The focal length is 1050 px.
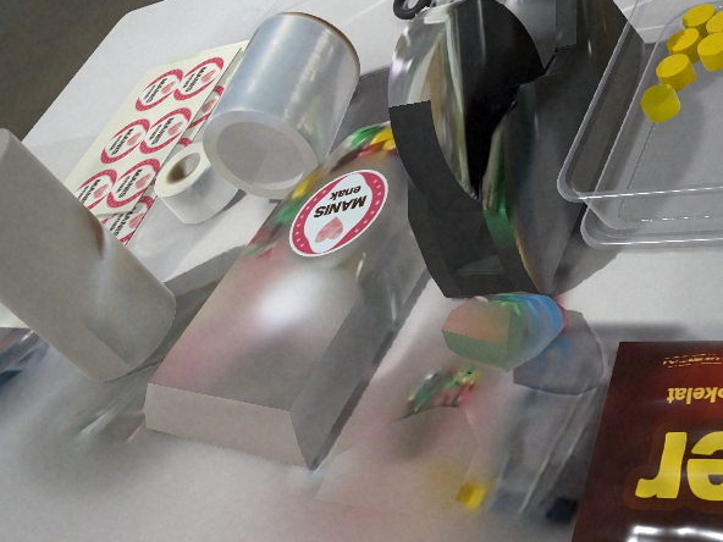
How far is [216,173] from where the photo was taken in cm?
71.6

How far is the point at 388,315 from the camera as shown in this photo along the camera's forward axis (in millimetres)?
538

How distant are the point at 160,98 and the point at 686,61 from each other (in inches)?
20.02

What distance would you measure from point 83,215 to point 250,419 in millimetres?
181

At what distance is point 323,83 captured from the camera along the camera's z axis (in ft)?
2.174

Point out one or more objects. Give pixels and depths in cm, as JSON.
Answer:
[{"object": "yellow sweet", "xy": [667, 105], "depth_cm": 51.9}, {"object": "off-white hollow cylinder", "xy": [72, 302], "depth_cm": 61.5}, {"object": "clear film roll", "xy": [276, 145], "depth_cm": 70.7}, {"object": "sticker sheet", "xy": [111, 159], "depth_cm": 87.6}]

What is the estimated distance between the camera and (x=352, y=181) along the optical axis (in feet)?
1.948

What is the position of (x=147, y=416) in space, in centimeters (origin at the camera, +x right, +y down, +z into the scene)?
(-12.1, 8.2, 59.2)

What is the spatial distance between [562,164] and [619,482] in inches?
6.96

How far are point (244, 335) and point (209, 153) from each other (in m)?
0.165

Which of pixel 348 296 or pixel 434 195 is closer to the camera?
pixel 434 195

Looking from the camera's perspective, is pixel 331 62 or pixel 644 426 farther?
pixel 331 62

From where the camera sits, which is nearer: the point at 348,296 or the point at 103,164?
the point at 348,296

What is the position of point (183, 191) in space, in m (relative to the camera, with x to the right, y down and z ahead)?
(-0.120, -0.054, 0.711)

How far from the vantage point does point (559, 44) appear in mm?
530

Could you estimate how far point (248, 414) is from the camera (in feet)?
1.720

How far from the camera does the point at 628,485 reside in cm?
38.8

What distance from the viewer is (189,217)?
729 millimetres
